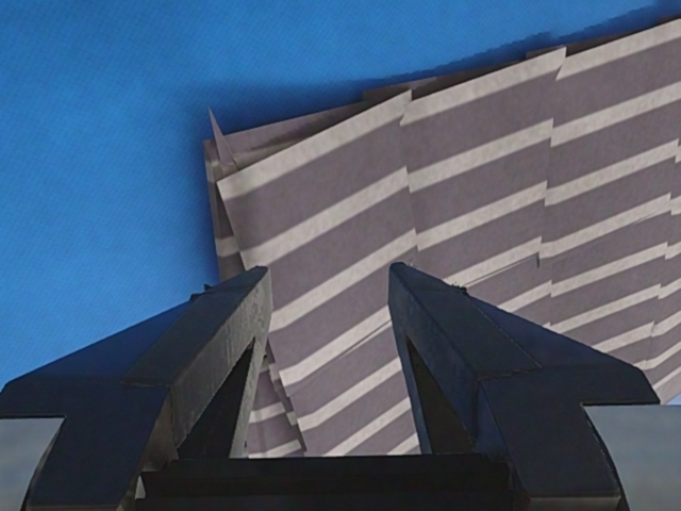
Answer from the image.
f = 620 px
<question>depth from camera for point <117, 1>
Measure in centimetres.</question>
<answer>It's 16.2 cm away.</answer>
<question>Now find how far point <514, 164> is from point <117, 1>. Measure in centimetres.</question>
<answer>About 14.7 cm apart.</answer>
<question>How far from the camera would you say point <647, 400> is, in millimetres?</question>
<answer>Maybe 83 mm.</answer>
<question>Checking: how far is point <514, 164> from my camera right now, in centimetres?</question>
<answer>Somewhere near 23.5 cm.</answer>
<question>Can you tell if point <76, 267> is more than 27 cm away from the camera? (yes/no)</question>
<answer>No</answer>
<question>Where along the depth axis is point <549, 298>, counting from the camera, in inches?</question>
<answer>It's roughly 11.3 in from the lens.</answer>
